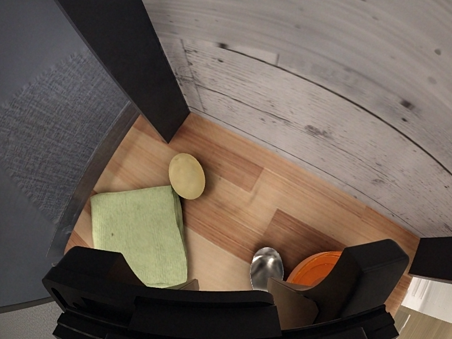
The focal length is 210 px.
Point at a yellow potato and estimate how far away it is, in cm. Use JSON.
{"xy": [184, 177], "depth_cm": 18.4}
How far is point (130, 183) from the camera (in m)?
0.218
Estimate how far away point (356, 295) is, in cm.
4.3
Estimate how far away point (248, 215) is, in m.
0.199
